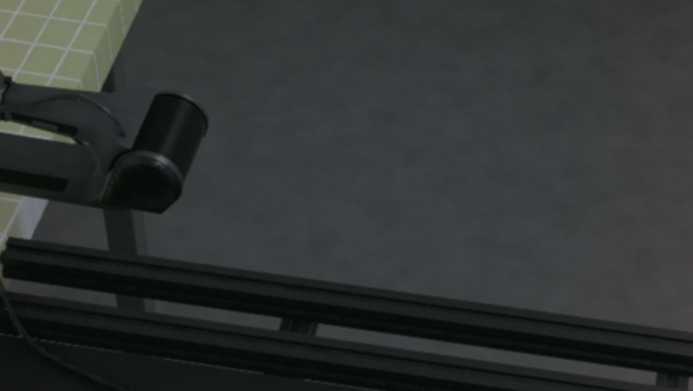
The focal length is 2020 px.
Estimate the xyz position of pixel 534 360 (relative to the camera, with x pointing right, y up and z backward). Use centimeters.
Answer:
(26.5, -23.3, -285.7)

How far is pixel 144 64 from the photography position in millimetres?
3358

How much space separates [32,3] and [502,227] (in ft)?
3.35

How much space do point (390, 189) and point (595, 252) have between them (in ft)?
1.10

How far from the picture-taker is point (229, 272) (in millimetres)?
1953

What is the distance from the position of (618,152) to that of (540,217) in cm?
19.5

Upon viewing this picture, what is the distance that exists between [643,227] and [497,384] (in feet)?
4.11

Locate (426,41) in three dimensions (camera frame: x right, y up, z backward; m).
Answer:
(0.133, 0.258, -3.382)

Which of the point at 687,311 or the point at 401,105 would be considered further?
the point at 401,105

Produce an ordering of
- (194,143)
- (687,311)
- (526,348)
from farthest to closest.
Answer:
(687,311), (526,348), (194,143)

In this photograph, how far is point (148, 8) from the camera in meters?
3.47

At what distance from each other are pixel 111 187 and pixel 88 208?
135.2 centimetres

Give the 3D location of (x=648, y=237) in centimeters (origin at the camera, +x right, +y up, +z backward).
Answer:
(45.3, -6.2, -303.1)

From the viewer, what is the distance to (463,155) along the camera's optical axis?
3.17m

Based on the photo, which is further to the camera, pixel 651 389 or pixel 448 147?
pixel 448 147

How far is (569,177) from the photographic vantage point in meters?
3.13

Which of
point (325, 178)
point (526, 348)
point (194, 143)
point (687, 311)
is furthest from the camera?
point (325, 178)

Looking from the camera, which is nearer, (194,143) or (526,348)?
(194,143)

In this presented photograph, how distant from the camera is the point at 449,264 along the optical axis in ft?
9.84

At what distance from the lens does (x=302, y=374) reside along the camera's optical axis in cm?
188.4

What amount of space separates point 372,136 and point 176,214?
13.74 inches

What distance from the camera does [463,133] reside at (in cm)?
321.1

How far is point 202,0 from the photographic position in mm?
3480
